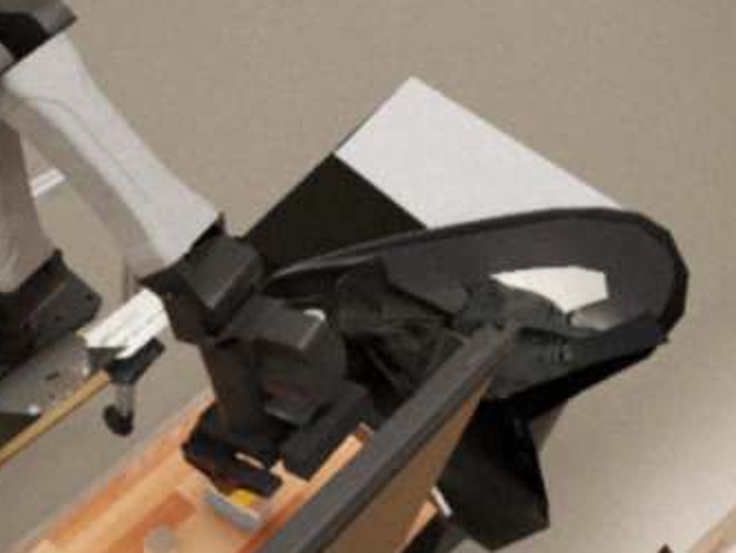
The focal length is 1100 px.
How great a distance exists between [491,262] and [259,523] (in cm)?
45.6

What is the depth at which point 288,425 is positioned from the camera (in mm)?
965

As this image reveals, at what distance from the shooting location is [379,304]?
1311 mm

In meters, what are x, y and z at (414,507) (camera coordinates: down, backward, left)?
(0.212, -1.019, -0.043)

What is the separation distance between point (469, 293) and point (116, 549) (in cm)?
50.5

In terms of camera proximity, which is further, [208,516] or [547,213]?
[547,213]

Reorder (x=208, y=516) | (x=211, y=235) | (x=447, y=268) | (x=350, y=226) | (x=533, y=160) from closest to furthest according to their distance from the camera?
(x=211, y=235) < (x=208, y=516) < (x=447, y=268) < (x=350, y=226) < (x=533, y=160)

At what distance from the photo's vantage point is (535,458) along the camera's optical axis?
1.343 metres

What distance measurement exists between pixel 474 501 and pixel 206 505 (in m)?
0.439

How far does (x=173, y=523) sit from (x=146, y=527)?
0.083 ft

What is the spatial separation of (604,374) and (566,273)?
0.137 m

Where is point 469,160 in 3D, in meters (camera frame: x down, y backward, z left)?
(-0.165, -1.551, -0.145)

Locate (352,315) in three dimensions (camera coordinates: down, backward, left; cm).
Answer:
(4.5, -130.6, 1.7)

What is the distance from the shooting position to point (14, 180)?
937 millimetres

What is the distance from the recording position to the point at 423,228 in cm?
146.3

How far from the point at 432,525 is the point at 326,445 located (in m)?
0.728

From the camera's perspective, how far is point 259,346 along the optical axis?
34.57 inches

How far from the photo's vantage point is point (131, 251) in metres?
0.857

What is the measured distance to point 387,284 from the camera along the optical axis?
1333 millimetres

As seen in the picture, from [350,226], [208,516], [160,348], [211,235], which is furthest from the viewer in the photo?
[350,226]

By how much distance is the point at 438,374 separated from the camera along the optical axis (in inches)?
32.60

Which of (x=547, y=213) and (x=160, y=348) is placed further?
(x=547, y=213)

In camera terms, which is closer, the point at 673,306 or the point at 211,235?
the point at 211,235
